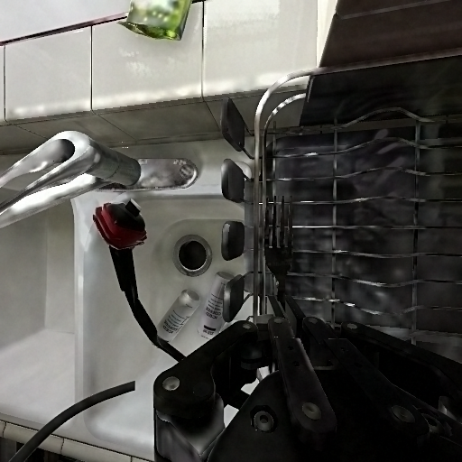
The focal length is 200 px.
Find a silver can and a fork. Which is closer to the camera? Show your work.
Silver can: at (176, 311), depth ≈ 50.2 cm
Fork: at (282, 265), depth ≈ 15.6 cm
Comparison: 15.6 < 50.2
Answer: fork
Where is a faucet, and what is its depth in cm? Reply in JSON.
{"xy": [166, 170], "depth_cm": 33.2}
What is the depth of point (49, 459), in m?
0.60
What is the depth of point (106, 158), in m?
0.27
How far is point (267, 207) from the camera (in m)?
0.16
